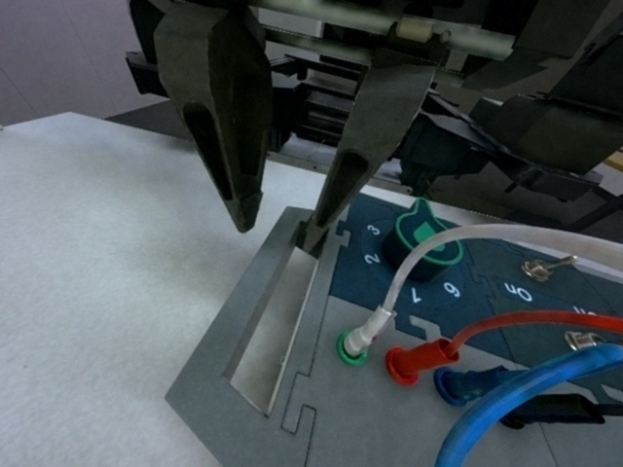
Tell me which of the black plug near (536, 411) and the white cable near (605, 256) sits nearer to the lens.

the white cable

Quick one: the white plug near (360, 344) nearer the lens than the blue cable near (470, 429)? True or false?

false

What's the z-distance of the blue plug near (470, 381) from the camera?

7.0 centimeters

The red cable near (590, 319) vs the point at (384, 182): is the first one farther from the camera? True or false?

false

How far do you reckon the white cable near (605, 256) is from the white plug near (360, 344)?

6.7 centimeters

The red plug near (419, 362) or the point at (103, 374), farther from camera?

the point at (103, 374)

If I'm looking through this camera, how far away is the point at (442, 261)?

10.4 centimeters

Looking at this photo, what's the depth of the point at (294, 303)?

18.2 centimeters

